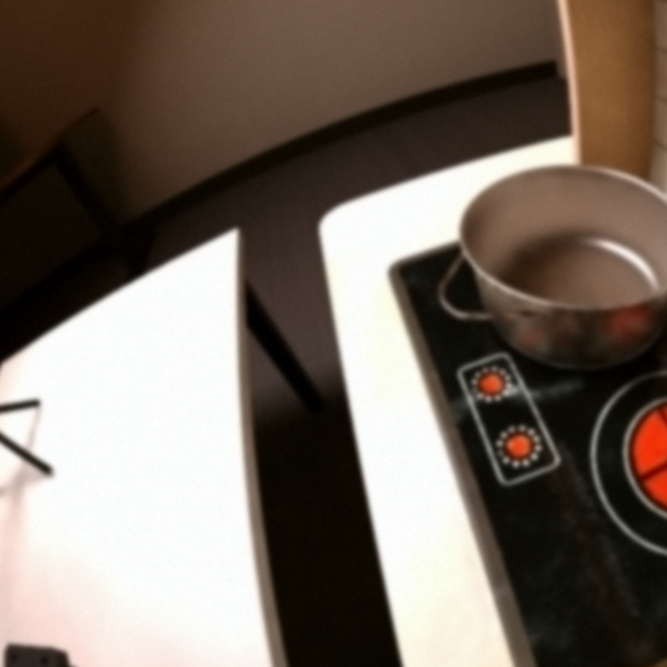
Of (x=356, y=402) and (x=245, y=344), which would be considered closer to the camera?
(x=356, y=402)

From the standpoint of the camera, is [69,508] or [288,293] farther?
[288,293]

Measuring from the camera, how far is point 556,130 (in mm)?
1447

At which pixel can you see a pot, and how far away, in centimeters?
(533,240), 25.0 centimeters

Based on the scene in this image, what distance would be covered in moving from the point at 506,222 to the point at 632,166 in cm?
13.5

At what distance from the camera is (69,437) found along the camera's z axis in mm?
491

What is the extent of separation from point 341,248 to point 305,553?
0.628 m

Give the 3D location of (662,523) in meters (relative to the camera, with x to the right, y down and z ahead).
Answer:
(0.130, 0.077, 0.124)

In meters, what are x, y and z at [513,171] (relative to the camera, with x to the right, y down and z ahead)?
(0.152, -0.140, 0.327)

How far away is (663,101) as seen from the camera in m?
0.204

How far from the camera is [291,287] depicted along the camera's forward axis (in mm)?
1298

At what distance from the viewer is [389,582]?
15.8 cm

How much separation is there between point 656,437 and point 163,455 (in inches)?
16.60

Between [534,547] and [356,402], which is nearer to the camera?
[534,547]

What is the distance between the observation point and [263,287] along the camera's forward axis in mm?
1354

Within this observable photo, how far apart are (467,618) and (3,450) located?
722 millimetres

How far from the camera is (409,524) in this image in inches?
6.82

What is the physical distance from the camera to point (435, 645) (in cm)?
13.4
